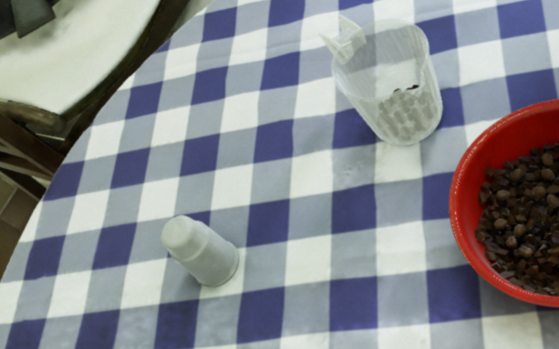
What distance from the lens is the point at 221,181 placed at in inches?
27.74

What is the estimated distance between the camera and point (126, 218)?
732 mm

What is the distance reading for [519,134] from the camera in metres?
0.55

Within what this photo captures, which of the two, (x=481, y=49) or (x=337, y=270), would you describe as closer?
(x=337, y=270)

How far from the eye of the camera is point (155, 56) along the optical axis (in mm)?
839

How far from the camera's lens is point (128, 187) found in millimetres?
752

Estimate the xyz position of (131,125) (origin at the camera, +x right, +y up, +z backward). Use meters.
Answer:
(-0.157, 0.053, -0.797)

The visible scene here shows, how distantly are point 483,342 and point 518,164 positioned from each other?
0.14 meters

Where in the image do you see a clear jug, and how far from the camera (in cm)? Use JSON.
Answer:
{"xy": [400, 113], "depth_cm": 58.5}

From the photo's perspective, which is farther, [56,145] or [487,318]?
[56,145]

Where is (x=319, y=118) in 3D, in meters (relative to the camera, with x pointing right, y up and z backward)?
(0.038, 0.053, -0.692)

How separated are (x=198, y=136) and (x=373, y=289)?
0.862 ft

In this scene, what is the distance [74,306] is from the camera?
0.70 meters

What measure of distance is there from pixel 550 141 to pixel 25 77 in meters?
0.97

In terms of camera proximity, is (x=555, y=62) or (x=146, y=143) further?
(x=146, y=143)

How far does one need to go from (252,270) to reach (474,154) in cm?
22.0

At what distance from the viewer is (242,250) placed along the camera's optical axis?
65.3 centimetres

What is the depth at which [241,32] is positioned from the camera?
801mm
